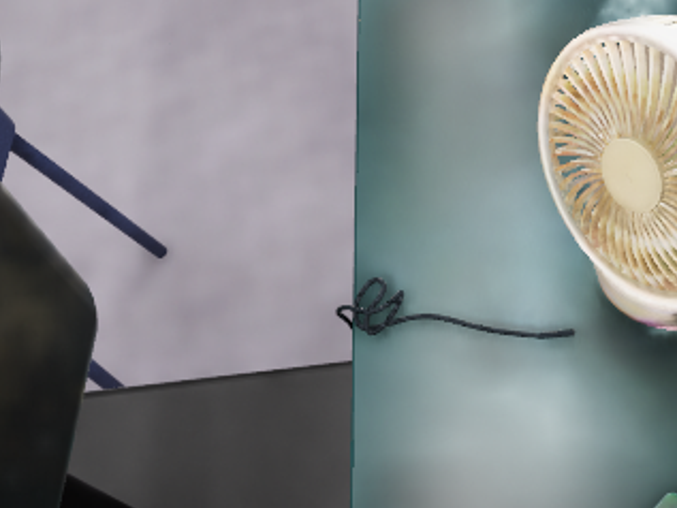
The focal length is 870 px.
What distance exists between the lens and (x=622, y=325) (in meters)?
0.559

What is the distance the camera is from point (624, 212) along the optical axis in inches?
17.02

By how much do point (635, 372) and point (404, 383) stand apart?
0.153 metres

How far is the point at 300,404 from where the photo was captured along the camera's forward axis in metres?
1.071

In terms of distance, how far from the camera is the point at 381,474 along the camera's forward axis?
0.552m

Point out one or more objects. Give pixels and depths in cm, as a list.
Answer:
- stool (99, 205): 146.9 cm

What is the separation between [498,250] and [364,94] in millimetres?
191

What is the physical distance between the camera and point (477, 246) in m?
0.619

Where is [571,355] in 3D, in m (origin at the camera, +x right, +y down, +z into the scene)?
(0.154, 0.067, 0.558)

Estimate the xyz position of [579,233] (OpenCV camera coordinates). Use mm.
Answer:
(135, -12, 473)

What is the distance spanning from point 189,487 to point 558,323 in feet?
2.047

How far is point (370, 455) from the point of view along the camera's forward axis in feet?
1.840

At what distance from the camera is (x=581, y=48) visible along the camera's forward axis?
41.5 cm

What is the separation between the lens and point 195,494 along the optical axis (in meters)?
1.048
